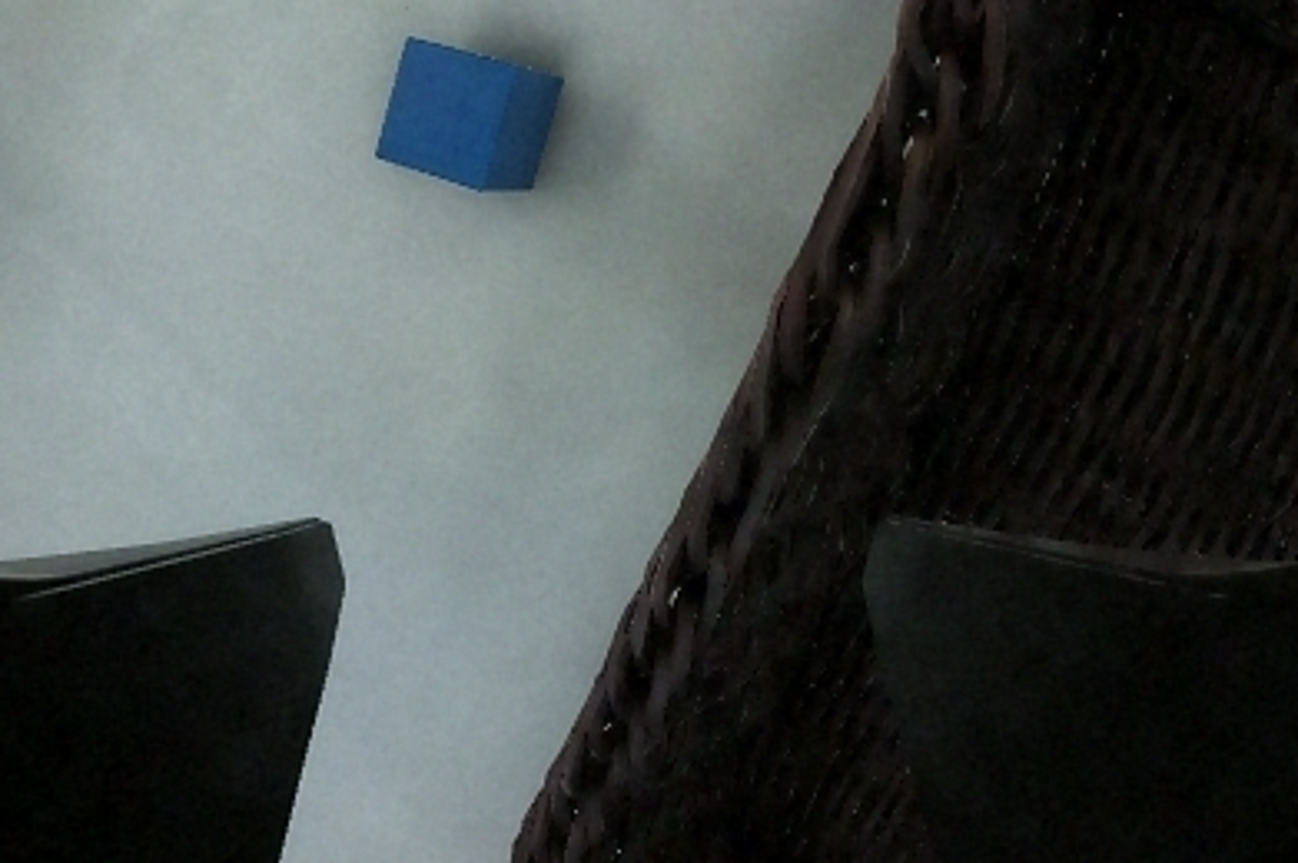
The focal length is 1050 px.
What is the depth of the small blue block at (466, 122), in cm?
23.4
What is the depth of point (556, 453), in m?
0.26
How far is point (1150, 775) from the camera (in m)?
0.06
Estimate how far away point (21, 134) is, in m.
0.31
